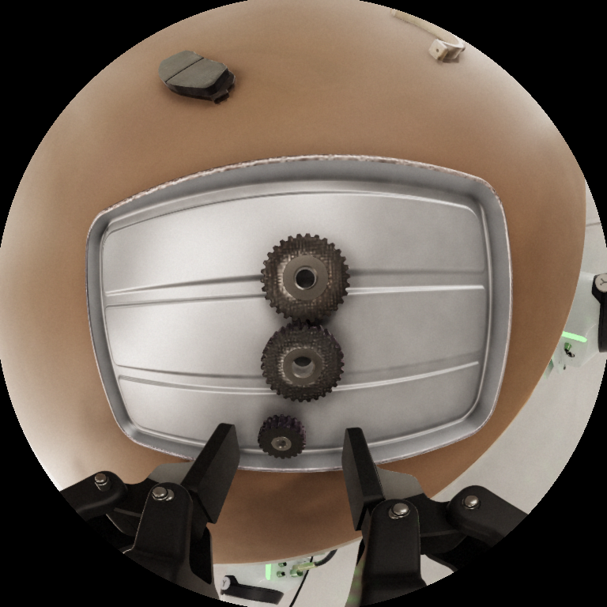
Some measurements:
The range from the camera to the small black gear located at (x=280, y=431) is 8.1cm.
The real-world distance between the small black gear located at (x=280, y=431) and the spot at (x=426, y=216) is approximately 11.9cm.
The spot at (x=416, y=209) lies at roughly 8.3cm from the camera.
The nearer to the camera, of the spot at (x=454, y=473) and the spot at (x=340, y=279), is the spot at (x=340, y=279).
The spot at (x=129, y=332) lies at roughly 8.7cm from the camera.
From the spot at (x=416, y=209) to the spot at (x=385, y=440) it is 12.0cm.
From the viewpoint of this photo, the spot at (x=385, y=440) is 9.4cm away.
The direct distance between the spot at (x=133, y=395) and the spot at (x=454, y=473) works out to 24.3cm.
